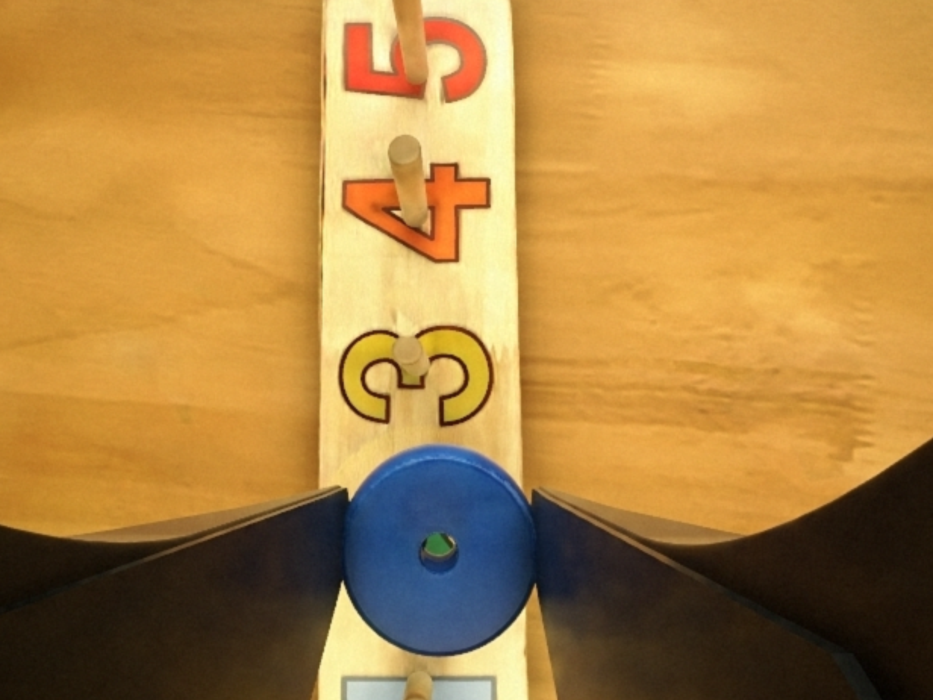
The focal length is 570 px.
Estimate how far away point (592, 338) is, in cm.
16.6
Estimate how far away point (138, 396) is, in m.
0.166
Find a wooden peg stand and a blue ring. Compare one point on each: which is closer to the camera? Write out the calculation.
Wooden peg stand: pixel (439, 373), depth ~ 15.4 cm
Blue ring: pixel (411, 502), depth ~ 10.8 cm
Depths: 10.8 < 15.4
Closer to the camera: blue ring
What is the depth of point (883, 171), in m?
0.170
